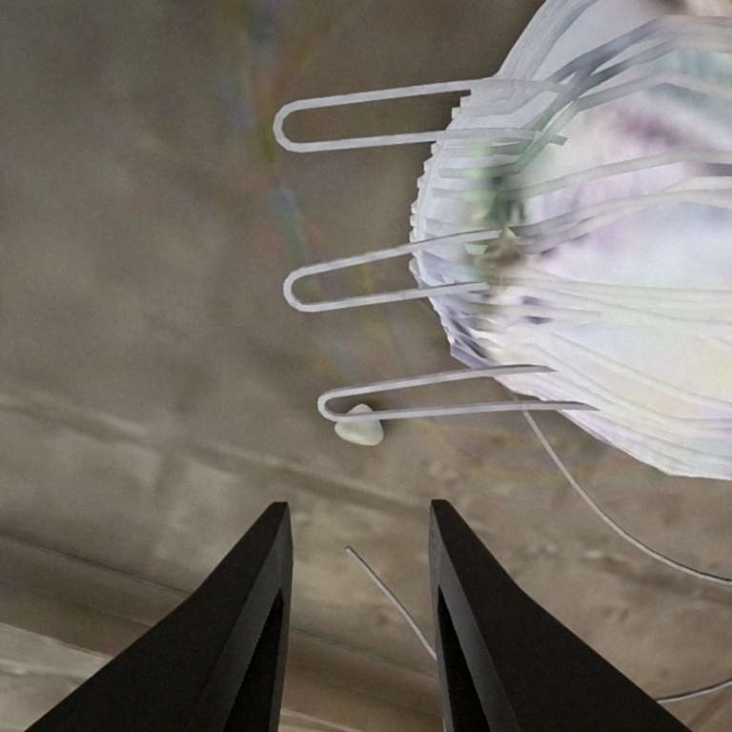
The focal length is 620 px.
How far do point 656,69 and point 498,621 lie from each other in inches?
2.56

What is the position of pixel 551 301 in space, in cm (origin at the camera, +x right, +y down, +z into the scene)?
(2.4, -0.8, 8.0)

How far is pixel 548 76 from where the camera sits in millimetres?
74

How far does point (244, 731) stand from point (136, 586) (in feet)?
0.242

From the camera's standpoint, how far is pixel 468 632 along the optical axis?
0.253ft

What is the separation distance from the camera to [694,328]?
77 mm

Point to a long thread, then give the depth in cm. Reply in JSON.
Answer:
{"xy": [585, 495], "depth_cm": 14.2}

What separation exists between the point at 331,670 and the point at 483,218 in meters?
0.137

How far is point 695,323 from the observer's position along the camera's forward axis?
7.6 cm

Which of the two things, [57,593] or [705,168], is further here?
[57,593]

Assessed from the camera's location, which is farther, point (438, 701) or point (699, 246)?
point (438, 701)

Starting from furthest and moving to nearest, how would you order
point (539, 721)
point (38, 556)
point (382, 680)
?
point (382, 680)
point (38, 556)
point (539, 721)

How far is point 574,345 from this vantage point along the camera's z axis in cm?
8.2

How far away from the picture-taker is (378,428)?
0.133 metres

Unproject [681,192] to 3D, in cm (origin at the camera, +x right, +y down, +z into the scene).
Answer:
(3.6, -2.0, 7.0)

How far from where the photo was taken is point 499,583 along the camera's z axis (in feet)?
0.263

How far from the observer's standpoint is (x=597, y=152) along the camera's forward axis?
7.2 cm

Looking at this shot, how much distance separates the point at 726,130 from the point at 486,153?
0.088ft
